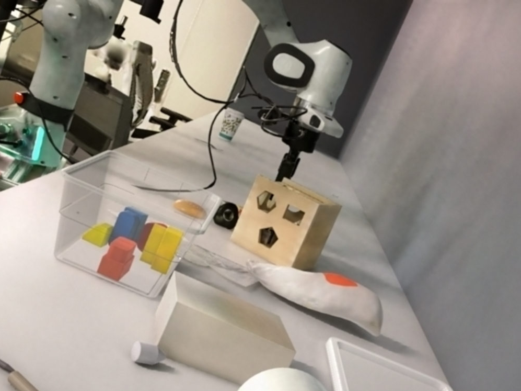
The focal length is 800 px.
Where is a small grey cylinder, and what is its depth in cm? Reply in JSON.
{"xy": [142, 348], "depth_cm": 84.8}
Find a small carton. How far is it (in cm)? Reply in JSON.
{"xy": [185, 336], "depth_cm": 89.4}
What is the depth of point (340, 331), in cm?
129.3
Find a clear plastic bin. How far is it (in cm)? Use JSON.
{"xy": [108, 199], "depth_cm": 102.2}
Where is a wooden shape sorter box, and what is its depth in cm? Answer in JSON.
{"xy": [314, 234], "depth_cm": 155.6}
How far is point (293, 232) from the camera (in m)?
1.526
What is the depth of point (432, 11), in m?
3.368
